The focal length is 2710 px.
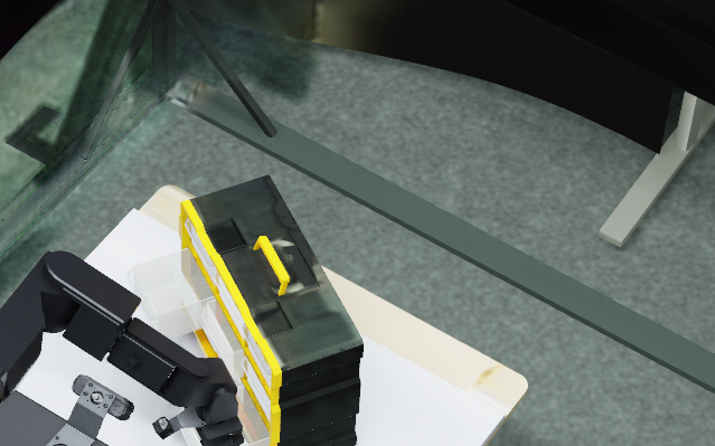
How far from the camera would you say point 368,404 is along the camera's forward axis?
470.9 centimetres

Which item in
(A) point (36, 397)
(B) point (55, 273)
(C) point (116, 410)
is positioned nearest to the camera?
(C) point (116, 410)

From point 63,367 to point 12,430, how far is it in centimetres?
73.0

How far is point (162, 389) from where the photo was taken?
440.7cm

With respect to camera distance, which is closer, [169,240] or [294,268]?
[294,268]

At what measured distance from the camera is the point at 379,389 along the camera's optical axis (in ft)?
15.516

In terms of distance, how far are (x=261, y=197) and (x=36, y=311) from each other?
49.6 centimetres

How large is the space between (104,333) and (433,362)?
701 mm

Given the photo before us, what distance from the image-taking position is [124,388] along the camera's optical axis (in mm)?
4707

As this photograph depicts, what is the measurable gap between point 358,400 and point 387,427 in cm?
17.0

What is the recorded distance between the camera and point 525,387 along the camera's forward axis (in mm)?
4765

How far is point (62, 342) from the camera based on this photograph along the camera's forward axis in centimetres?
476.4

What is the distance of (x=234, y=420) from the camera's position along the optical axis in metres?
4.490

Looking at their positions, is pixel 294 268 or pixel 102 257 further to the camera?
pixel 102 257

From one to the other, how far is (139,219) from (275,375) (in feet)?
2.271

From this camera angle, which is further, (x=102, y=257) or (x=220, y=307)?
(x=102, y=257)

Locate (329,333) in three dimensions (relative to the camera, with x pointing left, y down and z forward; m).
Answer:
(0.045, 0.180, 4.407)

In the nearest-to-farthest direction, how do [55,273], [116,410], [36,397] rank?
[116,410] < [55,273] < [36,397]

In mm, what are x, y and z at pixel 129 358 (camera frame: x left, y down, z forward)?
(368, 218, 4371)

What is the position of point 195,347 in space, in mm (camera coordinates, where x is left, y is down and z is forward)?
(285, 218, 4770)

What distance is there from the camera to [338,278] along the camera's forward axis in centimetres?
490.0

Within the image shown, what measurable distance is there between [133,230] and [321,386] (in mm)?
638

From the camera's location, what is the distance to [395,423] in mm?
4686
